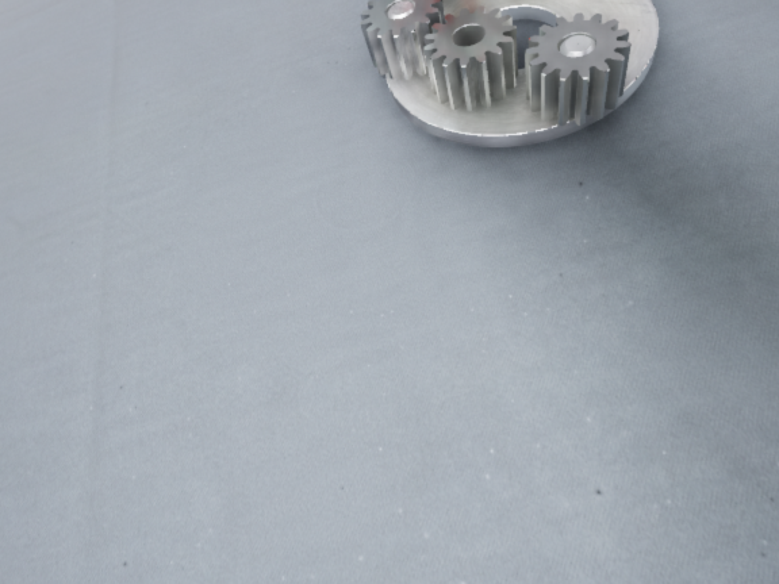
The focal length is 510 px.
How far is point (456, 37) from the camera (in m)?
0.24
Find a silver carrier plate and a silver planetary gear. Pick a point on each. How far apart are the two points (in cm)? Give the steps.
Silver carrier plate: pixel (483, 127), depth ≈ 23.8 cm
Silver planetary gear: pixel (468, 57), depth ≈ 22.5 cm
Difference in the image plane ≈ 2.8 cm
Depth difference = 23.8 − 22.5 = 1.3 cm
Distance = √(difference in the image plane² + depth difference²) = √(2.8² + 1.3²) = 3.1 cm
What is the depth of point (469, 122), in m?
0.24
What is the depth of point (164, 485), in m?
0.20
